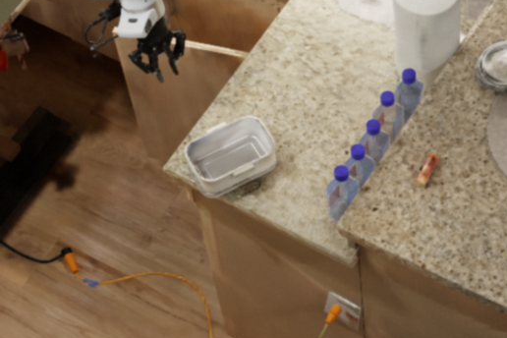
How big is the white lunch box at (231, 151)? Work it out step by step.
Physical size ≈ 19.4 cm
Endpoints: (192, 170), (270, 133)
Size in the image = sqrt((270 - 192)^2 + (170 - 133)^2) = 86 px
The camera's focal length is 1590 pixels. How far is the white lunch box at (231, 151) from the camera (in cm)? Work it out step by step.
Distance = focal length * physical size / size in the image = 1590 * 19.4 / 86 = 358.7 cm
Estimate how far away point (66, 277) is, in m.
4.454
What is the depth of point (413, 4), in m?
3.457
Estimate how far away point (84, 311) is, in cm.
439.2
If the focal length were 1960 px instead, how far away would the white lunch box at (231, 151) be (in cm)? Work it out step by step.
Distance = focal length * physical size / size in the image = 1960 * 19.4 / 86 = 442.1 cm
